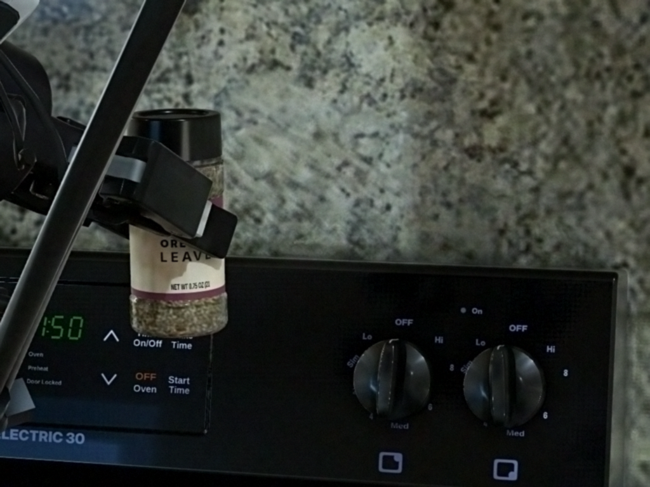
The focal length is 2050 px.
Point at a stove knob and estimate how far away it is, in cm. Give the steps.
Location: (396, 390)
Edge pixels: (365, 350), (423, 408)
Size in pixels = √((423 - 365)² + (408 - 350)²) = 82 px
True size ≈ 5.1 cm
Distance from the camera = focal length × true size / size in pixels = 2050 × 5.1 / 82 = 127.5 cm
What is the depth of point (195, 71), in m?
1.384
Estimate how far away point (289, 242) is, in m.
1.390
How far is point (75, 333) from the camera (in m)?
1.348
